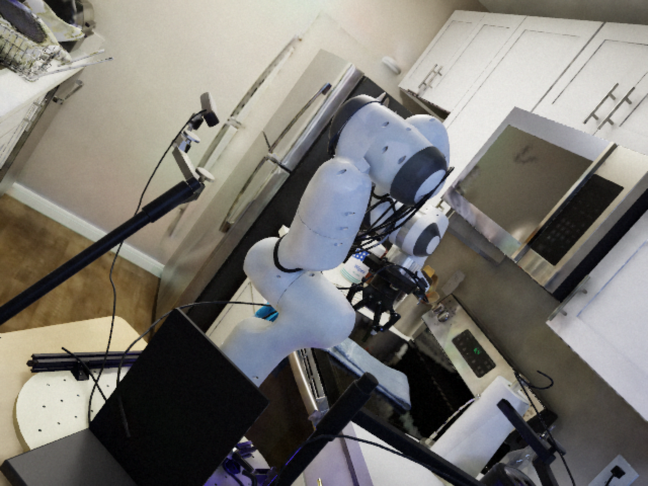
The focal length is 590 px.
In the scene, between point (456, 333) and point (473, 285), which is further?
point (473, 285)

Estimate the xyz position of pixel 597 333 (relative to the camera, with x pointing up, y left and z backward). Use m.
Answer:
(-0.222, -0.671, -1.439)

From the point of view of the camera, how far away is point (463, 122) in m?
2.560

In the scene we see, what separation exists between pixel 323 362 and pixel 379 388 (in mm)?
194

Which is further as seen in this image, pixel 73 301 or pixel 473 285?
pixel 73 301

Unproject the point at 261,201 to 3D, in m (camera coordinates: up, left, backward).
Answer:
(0.192, 0.292, -2.751)

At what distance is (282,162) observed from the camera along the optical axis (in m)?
2.693

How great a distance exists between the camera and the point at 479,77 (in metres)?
2.644

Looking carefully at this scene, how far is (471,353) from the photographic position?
2068mm

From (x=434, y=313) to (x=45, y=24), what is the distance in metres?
1.787

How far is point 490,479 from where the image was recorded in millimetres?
1330

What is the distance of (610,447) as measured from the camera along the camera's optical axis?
1.618 m

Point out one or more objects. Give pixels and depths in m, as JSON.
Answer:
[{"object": "cabinet door", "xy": [480, 48], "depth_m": 2.810}, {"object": "wire rack", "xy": [42, 66], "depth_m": 2.133}]

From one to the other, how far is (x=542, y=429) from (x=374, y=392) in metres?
0.517

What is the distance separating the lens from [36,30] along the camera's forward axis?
2.051m

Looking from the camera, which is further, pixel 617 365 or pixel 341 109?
pixel 617 365

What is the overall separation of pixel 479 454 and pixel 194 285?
1.713 metres

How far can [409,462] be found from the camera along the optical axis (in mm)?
1514
